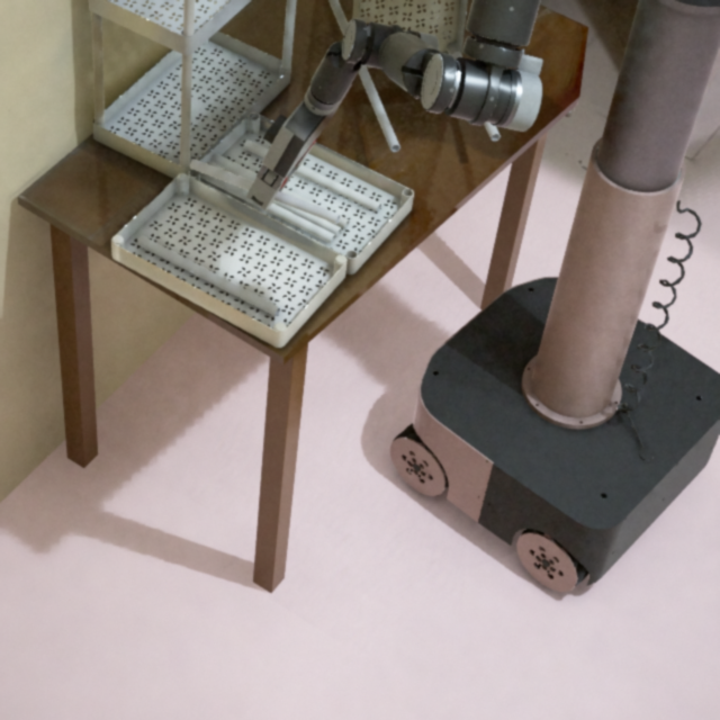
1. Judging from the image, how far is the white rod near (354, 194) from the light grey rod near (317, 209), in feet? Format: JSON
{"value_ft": 0.5}
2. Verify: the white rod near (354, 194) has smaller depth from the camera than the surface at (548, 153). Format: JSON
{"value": true}
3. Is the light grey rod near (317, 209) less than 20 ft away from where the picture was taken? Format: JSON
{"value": true}
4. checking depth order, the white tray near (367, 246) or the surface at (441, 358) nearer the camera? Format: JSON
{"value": "white tray near (367, 246)"}
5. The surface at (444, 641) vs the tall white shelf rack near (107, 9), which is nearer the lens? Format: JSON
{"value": "tall white shelf rack near (107, 9)"}
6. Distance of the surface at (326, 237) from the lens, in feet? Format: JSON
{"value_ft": 8.7}
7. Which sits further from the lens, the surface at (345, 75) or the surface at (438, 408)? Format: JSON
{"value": "surface at (438, 408)"}
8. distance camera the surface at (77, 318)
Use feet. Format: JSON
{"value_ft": 9.6}
